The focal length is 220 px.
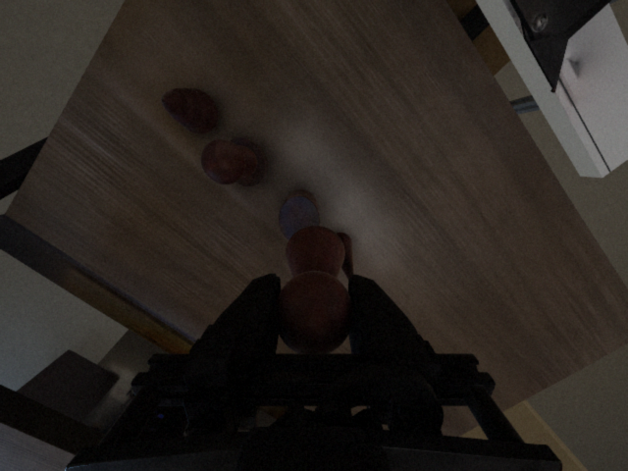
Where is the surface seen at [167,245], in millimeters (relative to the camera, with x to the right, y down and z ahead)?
(-155, 11, 237)

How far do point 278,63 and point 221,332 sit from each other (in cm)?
20.7

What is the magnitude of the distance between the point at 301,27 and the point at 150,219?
0.22m

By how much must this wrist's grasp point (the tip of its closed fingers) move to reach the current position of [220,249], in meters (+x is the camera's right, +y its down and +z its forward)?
(-0.100, -0.013, 0.131)

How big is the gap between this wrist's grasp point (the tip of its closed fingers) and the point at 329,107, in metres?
0.17

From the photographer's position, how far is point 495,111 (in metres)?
0.20

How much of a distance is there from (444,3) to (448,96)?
6.4 cm

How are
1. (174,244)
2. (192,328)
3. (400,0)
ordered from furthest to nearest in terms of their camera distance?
(192,328) > (174,244) > (400,0)

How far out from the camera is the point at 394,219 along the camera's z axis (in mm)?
230

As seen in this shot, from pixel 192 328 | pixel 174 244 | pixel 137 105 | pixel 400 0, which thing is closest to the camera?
pixel 400 0

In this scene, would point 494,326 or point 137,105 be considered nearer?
point 137,105

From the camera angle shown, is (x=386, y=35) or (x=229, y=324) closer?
(x=229, y=324)

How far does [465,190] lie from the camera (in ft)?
0.73

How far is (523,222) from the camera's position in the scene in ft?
0.76

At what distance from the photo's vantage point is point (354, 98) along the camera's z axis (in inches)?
7.62

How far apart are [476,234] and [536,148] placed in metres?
0.09

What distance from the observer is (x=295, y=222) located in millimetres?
189

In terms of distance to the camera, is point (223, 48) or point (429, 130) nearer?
point (223, 48)

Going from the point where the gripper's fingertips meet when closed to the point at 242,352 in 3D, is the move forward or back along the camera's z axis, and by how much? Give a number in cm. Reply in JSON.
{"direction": "back", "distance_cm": 4.6}

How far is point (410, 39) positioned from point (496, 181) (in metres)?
0.15

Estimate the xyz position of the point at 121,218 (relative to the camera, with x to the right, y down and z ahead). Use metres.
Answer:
(-0.195, -0.017, 0.227)

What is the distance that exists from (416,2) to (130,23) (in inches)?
8.76

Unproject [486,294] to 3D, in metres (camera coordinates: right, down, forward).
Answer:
(0.201, 0.069, 0.262)

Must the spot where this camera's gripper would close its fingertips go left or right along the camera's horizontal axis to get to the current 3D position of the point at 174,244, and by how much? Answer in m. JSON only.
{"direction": "left", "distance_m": 0.148}

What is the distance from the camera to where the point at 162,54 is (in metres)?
0.18

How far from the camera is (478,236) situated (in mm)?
238

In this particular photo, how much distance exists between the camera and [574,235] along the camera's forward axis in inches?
9.39
